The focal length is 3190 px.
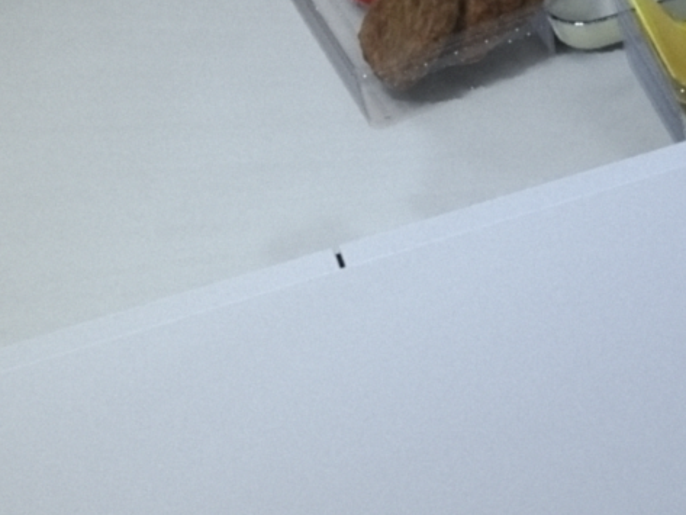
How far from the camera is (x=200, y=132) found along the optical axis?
1.997m

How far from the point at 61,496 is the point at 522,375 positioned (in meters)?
0.175

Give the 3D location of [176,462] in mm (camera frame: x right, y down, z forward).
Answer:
(-61, 75, 1175)

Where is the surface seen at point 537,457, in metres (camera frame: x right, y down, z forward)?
(0.069, 0.072, 1.141)

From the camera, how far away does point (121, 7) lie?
211.0 centimetres

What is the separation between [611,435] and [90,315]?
78.7cm

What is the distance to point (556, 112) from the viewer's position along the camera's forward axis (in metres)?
1.946

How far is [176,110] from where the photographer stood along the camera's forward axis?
2018 millimetres

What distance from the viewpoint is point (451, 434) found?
1158 millimetres

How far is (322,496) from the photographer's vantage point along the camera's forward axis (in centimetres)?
114.7

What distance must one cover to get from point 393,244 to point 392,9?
753 mm

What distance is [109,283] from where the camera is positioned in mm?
1907

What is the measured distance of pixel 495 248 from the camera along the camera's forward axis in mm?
1228

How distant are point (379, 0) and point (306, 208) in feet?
0.520

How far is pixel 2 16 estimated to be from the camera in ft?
6.980

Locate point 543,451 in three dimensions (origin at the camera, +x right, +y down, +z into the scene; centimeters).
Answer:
(7.2, 7.0, 114.2)
